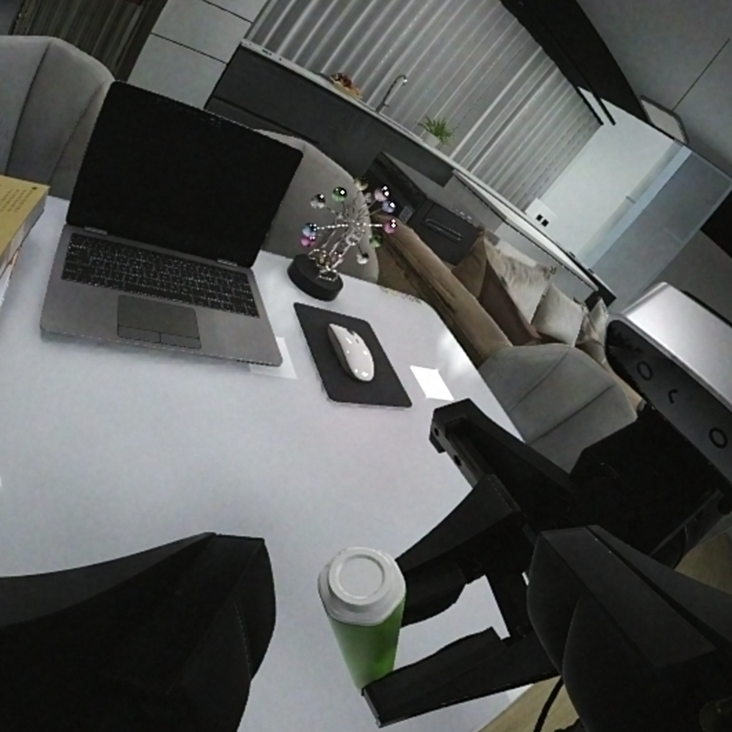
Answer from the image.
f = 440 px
(1) Measure how far pixel (696, 436) is from the gripper's fingertips. (in cm)
Solution: about 9.2 cm
(2) My fingers vs pixel (410, 674): how far apart, left to right, in cm?
Solution: right: 0.4 cm
(3) Relative to the gripper, how far over to the left or right is pixel (716, 359), in cm?
Solution: right: 8.0 cm
(4) Tell me how much farther the gripper must advance to line up with pixel (410, 674). (in cm)
Solution: about 2.3 cm
(5) In the wrist cam, what up/down offset separates the end effector's pointing axis from pixel (716, 359), in cm?
Solution: up: 4.3 cm
